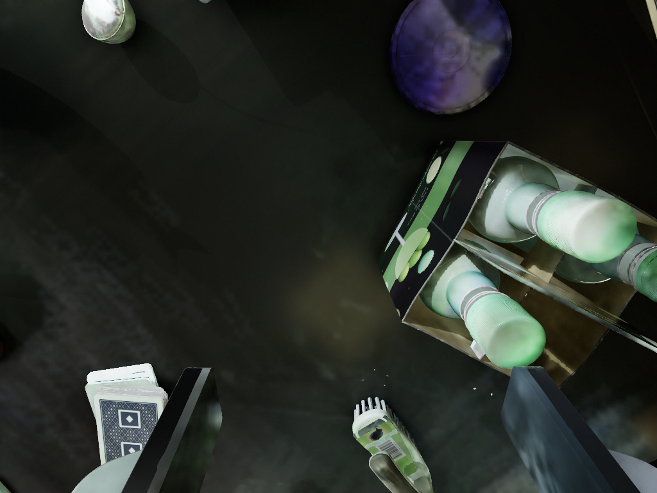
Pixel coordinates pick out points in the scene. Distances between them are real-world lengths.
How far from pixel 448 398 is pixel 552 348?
149 mm

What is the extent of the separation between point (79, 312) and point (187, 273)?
11.0 cm

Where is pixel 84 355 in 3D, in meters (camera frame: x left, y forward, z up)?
(0.232, 0.342, -0.104)

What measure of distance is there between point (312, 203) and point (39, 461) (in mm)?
401

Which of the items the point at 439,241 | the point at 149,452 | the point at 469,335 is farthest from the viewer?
the point at 469,335

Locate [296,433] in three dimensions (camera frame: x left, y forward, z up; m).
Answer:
(0.033, 0.369, -0.192)

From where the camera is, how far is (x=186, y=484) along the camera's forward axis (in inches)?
3.23

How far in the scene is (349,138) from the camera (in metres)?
0.286

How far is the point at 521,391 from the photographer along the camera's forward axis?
98 mm

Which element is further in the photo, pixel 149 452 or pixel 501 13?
pixel 501 13

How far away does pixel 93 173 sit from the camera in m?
0.293

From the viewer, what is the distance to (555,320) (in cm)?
24.6

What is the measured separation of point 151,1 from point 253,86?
9.0 cm

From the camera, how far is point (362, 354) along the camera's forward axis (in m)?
0.342

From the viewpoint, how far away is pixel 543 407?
8.8 cm

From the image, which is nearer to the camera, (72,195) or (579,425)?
(579,425)

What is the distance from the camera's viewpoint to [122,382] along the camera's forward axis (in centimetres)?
34.3
